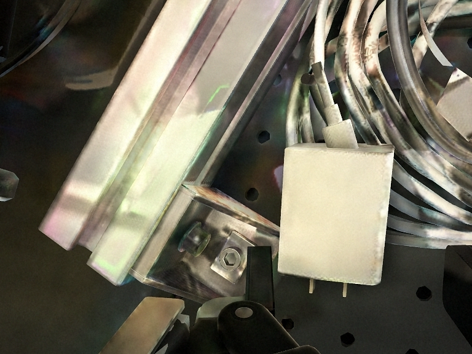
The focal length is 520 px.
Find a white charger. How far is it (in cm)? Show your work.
Location: (321, 245)
Edge pixels: (331, 280), (339, 148)
Size in pixels = √((339 - 331)² + (280 - 148)²) = 132 px
Real size ≈ 4.7 cm
Distance from the camera = focal length · real size / size in pixels = 520 · 4.7 / 132 = 18.5 cm
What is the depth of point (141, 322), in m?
0.107
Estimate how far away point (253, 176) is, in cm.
22.2
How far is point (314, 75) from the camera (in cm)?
18.5
